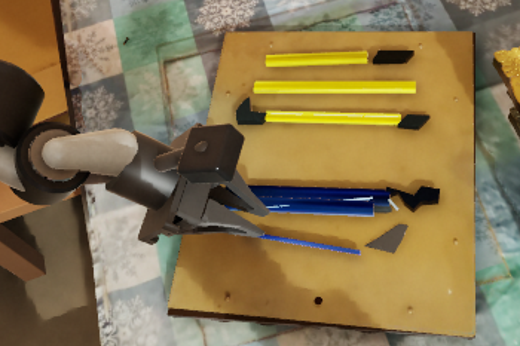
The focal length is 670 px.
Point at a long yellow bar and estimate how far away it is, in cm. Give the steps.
Pixel: (245, 107)
Edge pixels: (236, 110), (430, 116)
Size in the image = √((430 - 236)² + (116 - 110)²) = 194 px
True size ≈ 21.0 cm
Depth = focal length × true size / size in the image = 670 × 21.0 / 194 = 72.5 cm
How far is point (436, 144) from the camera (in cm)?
69.5
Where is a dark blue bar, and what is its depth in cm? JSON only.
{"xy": [381, 193], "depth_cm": 66.4}
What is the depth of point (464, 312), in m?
0.606
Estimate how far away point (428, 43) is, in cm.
76.0
